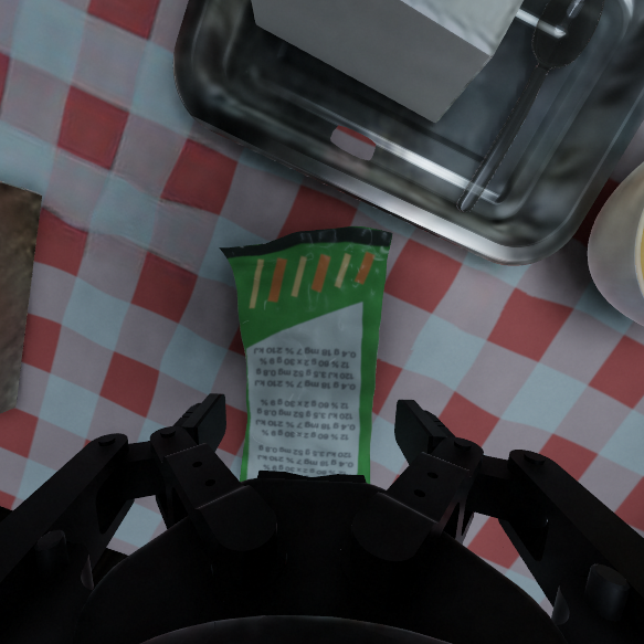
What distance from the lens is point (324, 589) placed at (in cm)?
4.9

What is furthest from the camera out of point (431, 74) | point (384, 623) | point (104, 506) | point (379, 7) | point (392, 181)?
point (392, 181)

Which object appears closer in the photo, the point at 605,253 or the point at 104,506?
the point at 104,506

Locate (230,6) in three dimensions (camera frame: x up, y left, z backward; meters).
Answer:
(0.180, 0.057, -0.174)

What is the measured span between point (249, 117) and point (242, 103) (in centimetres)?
1.5

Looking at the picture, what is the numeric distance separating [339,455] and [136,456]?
0.127 metres

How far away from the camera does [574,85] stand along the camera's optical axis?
0.200 metres

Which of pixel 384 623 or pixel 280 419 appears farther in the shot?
pixel 280 419

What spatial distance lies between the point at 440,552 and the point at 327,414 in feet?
0.379

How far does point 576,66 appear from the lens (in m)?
0.198

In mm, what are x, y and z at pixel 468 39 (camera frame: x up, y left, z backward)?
(117, -58, -140)

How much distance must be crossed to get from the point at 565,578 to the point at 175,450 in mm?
101

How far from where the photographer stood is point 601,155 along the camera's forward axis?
0.190 m

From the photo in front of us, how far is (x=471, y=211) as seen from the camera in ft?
0.669

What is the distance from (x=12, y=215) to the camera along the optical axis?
0.534 feet

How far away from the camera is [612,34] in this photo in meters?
0.199

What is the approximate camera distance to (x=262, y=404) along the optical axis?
0.172 m
